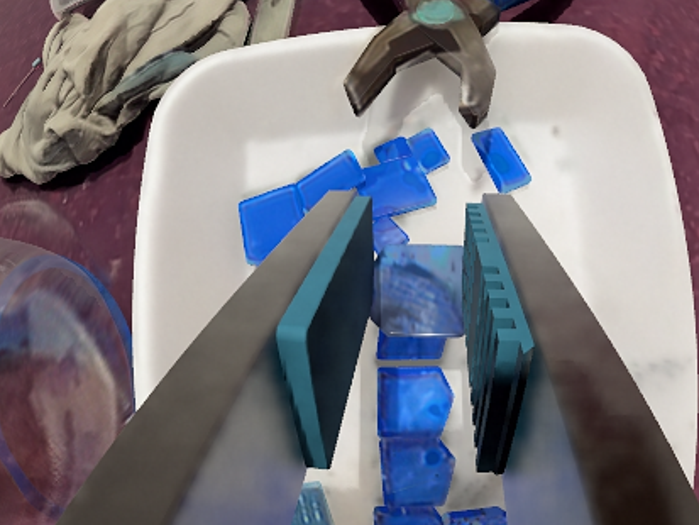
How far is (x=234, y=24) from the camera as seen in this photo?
14.6cm

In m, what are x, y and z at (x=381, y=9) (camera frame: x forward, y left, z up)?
(0.141, -0.010, 0.097)

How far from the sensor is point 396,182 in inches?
4.69

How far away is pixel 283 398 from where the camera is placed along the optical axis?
0.041 metres

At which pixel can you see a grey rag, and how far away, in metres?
(85, 109), 0.133 metres

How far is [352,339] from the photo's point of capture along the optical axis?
63 millimetres

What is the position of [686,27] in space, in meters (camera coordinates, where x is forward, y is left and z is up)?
(0.117, -0.140, 0.103)

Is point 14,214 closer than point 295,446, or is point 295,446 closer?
point 295,446

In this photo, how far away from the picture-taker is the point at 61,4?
158 millimetres

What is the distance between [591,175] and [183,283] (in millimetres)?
125

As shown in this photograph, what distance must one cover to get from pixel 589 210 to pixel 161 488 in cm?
12.1

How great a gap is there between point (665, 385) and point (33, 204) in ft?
0.823

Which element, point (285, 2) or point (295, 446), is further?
point (285, 2)

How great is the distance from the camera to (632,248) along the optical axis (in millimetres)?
96

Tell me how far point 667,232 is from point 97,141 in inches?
7.65

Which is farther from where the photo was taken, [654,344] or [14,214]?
[14,214]

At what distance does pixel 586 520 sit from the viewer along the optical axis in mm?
18

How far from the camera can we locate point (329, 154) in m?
0.129
